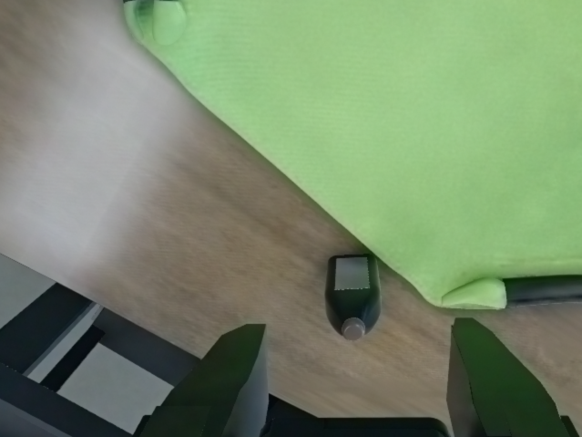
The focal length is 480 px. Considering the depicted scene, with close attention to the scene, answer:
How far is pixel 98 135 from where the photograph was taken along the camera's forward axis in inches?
8.00

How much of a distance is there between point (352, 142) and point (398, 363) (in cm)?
10.9

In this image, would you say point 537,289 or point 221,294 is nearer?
point 537,289

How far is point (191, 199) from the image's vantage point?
208 mm

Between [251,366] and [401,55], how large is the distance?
12.3 centimetres

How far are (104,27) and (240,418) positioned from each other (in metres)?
0.150

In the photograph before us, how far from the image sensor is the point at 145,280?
8.85 inches

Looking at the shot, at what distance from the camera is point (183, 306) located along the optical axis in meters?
0.228

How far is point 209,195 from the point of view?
20.7 centimetres

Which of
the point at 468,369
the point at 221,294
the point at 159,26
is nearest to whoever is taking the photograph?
the point at 468,369

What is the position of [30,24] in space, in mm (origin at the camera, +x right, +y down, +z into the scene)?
(-95, -73, 191)

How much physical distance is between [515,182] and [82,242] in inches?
7.31

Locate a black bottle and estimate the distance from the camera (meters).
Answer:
(362,289), 0.179 meters

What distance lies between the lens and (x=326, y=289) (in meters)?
0.185

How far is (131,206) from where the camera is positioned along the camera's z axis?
0.698 feet

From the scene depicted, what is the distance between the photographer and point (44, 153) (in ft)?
0.685

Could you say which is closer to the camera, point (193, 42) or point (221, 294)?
point (193, 42)

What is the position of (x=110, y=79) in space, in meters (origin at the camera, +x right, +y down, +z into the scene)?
(-0.068, -0.054, 0.194)
